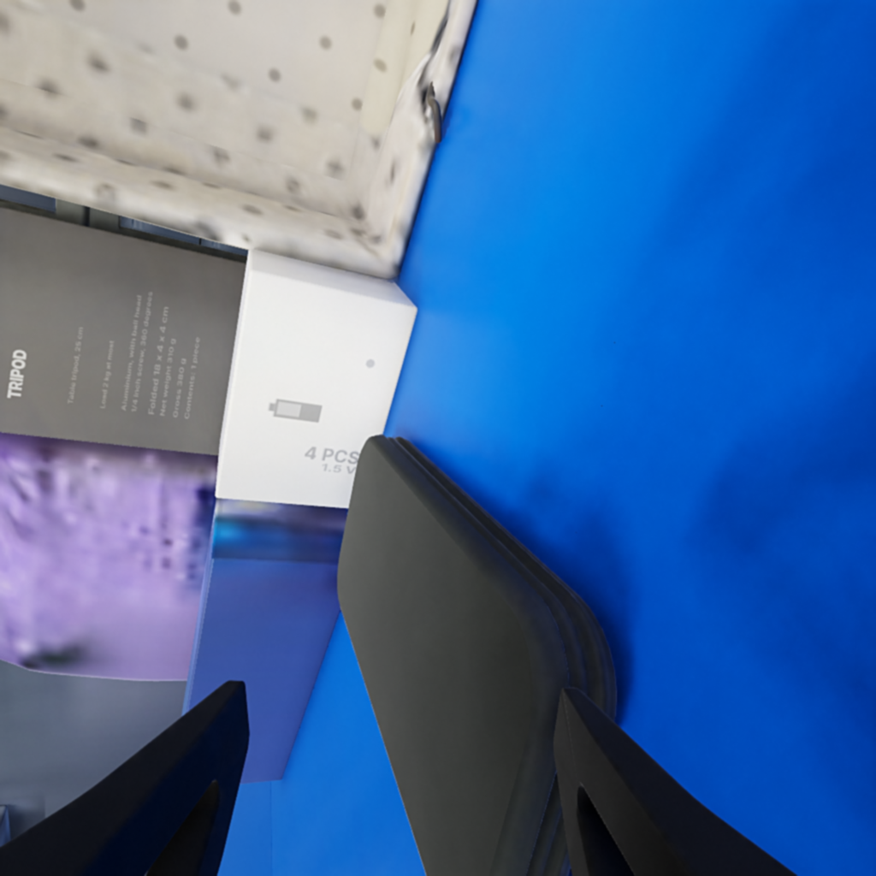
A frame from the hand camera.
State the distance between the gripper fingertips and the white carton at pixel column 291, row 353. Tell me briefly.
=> roughly 23.6 cm
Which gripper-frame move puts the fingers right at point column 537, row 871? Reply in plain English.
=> Should be 3.0 cm to the right, 6.3 cm down and 1.3 cm forward.
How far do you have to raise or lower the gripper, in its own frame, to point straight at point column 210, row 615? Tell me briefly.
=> Move the gripper 14.6 cm down.
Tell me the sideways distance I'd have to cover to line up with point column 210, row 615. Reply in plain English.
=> 13.3 cm to the left to line up with point column 210, row 615.
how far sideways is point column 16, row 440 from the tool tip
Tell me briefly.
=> 27.8 cm to the left, approximately.
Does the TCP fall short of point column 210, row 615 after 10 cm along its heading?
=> Yes
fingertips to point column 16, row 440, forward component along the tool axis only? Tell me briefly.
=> Still 29.1 cm.
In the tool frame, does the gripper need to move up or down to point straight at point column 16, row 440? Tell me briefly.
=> Shift down.
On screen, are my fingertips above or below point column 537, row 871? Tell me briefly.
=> The fingertips appear above point column 537, row 871 in the image.
